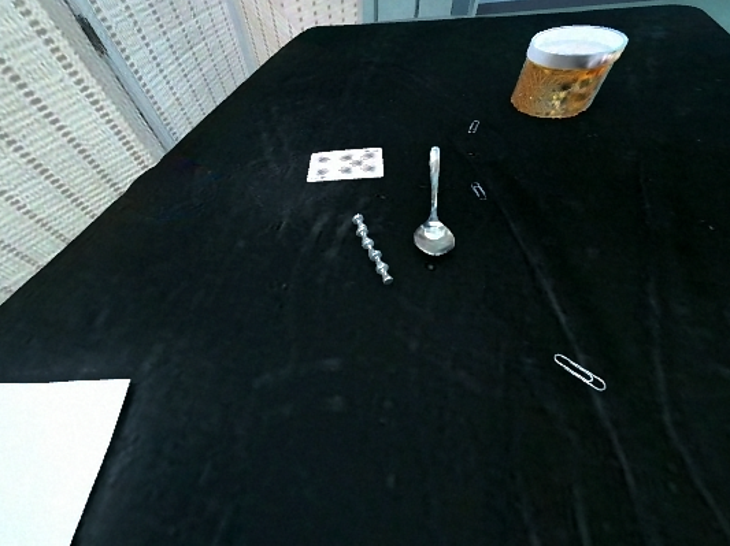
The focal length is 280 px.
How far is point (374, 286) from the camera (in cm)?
22.9
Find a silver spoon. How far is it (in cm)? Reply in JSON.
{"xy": [428, 234], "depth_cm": 25.0}
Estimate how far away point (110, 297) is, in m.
0.262
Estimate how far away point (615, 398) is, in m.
0.163
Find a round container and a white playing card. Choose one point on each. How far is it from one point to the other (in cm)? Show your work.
Round container: pixel (552, 52), depth ≈ 28.9 cm
White playing card: pixel (341, 164), depth ≈ 32.8 cm
Gap in the image plane ≈ 23.8 cm
Depth gap = 32.8 - 28.9 = 3.9 cm
Distance = sqrt(gap in the image plane^2 + depth gap^2) = sqrt(23.8^2 + 3.9^2) = 24.1 cm
